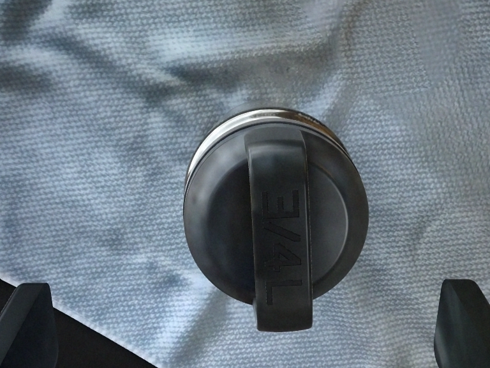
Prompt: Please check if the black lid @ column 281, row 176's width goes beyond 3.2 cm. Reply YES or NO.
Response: YES

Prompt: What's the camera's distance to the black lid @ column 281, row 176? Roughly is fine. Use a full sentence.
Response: From the lens, the black lid @ column 281, row 176 is about 0.19 m away.

